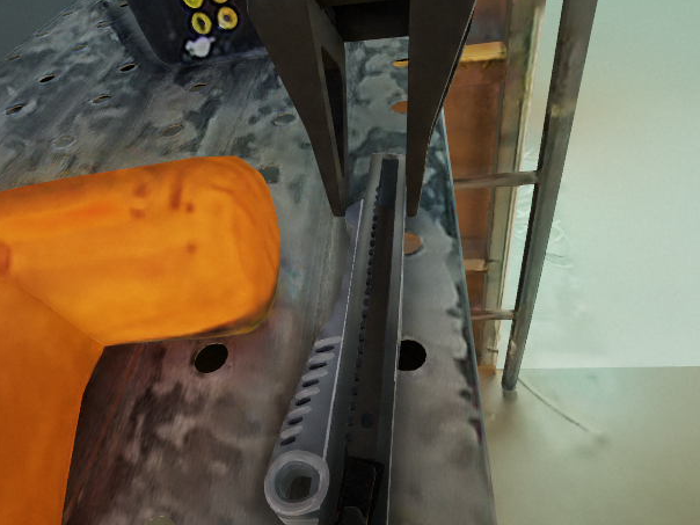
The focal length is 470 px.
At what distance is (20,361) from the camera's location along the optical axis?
0.407 ft

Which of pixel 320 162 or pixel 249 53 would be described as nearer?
pixel 320 162

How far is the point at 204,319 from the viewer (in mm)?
136

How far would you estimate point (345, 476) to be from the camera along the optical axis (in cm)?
11.4

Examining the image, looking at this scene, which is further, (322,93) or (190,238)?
(322,93)

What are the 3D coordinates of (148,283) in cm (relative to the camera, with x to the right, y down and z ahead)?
(-5.6, 0.6, 12.9)

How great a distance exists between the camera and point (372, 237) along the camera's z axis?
0.17 metres

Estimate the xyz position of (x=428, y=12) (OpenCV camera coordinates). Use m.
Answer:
(0.024, -0.075, 0.141)

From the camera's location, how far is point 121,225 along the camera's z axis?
5.11 inches

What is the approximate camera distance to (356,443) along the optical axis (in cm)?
12.3

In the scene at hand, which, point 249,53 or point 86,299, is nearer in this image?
point 86,299

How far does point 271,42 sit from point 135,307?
9.2 centimetres

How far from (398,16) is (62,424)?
17.9 cm

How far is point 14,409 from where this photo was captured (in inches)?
4.55

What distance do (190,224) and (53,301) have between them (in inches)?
1.89

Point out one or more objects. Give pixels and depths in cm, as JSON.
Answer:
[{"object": "grey utility knife handle", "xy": [301, 451], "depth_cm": 12.3}]

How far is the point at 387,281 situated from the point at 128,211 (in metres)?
0.08

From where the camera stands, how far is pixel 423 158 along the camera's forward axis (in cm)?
16.4
